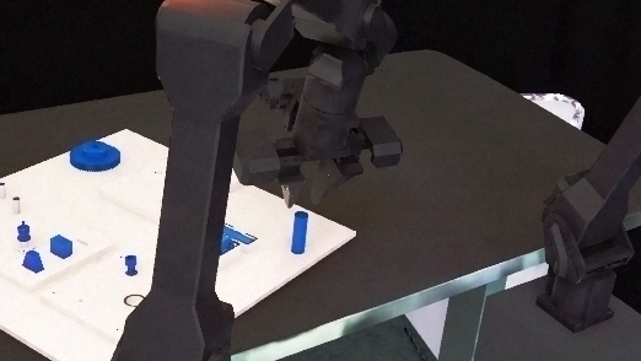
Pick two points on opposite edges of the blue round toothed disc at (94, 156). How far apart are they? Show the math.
Real size: about 6.0 cm
Opposite edges: (70, 156), (120, 156)
Size in pixels = 120 - 70 = 50 px
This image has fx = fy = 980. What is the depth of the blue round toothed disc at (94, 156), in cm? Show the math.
Distance from the camera = focal length * real size / size in pixels = 980 * 6.0 / 50 = 117.6 cm
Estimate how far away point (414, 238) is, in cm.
119.6
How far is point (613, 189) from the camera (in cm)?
100.0
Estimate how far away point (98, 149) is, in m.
1.24
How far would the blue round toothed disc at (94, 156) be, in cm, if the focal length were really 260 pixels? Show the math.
Distance from the camera = focal length * real size / size in pixels = 260 * 6.0 / 50 = 31.2 cm
